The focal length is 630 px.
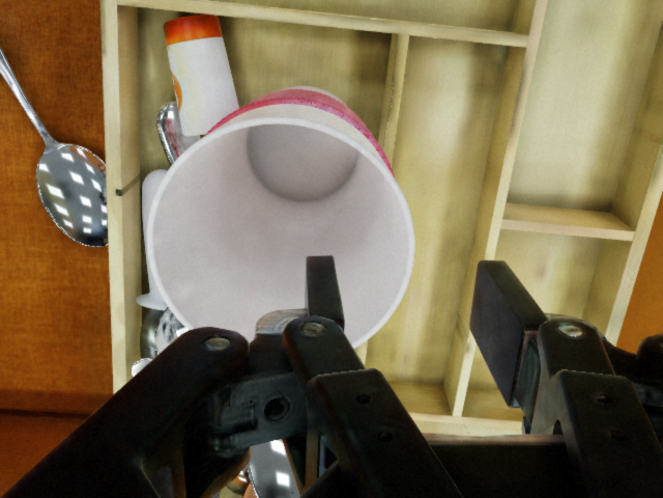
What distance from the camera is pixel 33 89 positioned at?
0.469 metres

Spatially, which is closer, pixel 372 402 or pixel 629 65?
pixel 372 402

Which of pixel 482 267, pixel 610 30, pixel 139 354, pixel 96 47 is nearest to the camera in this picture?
pixel 482 267

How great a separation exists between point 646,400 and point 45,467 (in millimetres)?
105

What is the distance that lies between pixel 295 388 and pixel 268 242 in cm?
19.7

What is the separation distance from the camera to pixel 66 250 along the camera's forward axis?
513 mm

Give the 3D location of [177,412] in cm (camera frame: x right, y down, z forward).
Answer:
(-2.4, 2.5, 9.8)

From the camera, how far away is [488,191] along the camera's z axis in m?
0.361

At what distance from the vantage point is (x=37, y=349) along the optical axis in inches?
21.63

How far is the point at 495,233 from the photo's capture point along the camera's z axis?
1.153 ft

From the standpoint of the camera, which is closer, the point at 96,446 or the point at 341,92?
the point at 96,446

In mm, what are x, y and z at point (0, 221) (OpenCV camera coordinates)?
(-266, -22, 505)

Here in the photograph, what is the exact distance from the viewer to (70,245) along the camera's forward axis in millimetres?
512

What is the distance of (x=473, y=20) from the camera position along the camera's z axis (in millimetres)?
342

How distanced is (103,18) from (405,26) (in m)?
0.150

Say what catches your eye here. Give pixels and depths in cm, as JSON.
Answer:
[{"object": "spoon", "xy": [77, 203], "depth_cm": 49.5}]

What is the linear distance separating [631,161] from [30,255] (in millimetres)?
450

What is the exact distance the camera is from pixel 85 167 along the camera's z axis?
485 millimetres
